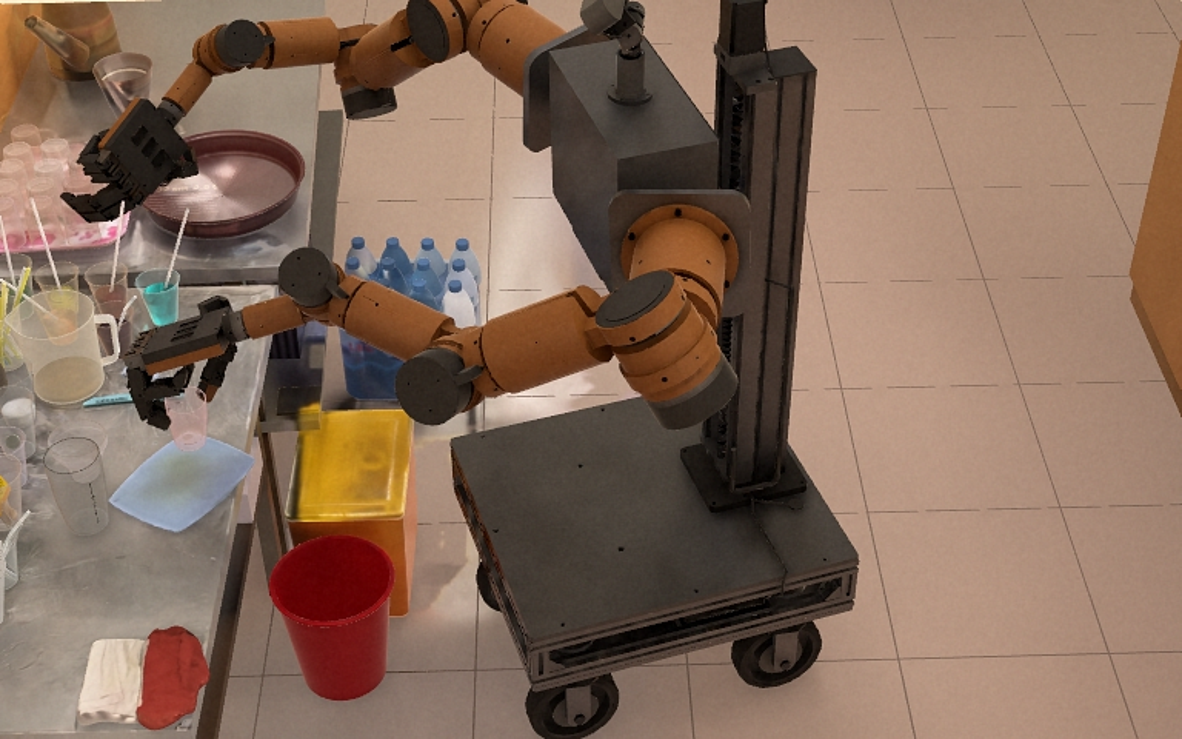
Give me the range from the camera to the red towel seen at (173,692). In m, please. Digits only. 2.40
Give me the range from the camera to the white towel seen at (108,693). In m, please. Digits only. 2.39
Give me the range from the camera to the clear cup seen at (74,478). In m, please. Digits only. 2.57
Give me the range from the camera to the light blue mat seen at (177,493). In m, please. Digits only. 2.72
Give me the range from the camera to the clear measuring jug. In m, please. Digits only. 2.80
